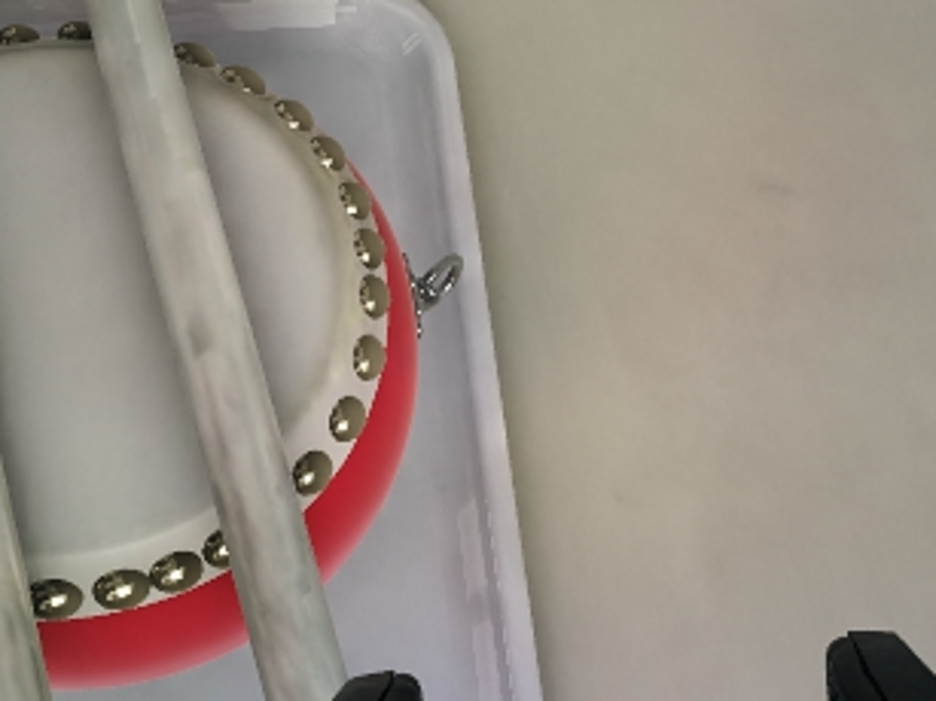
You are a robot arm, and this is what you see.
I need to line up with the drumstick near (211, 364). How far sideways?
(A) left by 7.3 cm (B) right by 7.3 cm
(A)
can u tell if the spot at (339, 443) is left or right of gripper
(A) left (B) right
(A)
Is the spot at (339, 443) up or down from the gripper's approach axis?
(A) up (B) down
(B)
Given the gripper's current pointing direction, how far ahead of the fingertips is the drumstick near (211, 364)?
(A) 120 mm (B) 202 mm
(A)
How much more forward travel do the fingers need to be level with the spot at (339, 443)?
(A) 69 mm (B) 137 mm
(B)
